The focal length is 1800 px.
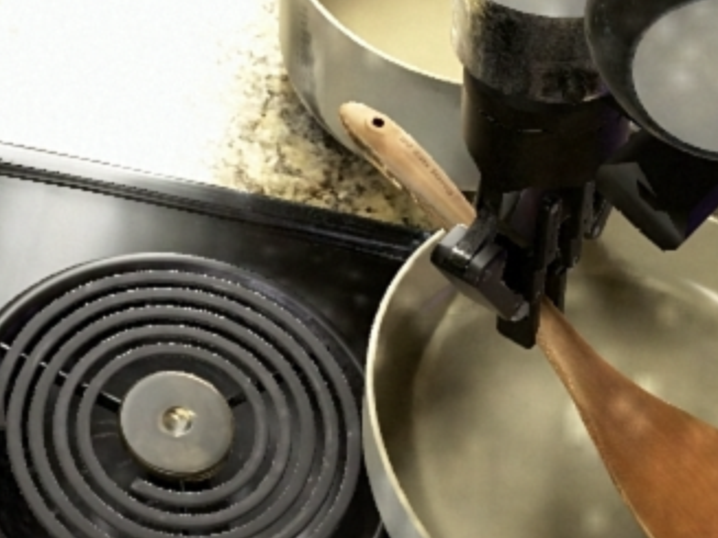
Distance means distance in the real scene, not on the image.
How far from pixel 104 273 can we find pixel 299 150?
0.201 m

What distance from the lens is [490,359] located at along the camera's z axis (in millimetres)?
959

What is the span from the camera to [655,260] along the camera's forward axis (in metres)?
1.002

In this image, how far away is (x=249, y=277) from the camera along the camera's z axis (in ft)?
3.214

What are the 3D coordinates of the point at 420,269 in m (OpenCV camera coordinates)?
(0.031, 0.000, 0.929)

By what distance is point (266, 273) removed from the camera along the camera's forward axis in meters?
0.983

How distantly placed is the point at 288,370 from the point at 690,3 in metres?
0.391

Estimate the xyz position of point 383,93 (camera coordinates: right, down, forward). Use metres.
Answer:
(0.014, -0.102, 1.052)

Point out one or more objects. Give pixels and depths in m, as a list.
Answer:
- wooden spatula (716, 497): 0.908 m

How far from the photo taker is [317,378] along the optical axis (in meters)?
0.937

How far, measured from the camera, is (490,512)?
901mm

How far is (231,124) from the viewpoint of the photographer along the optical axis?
1.122m

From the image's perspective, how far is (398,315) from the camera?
92.8 cm
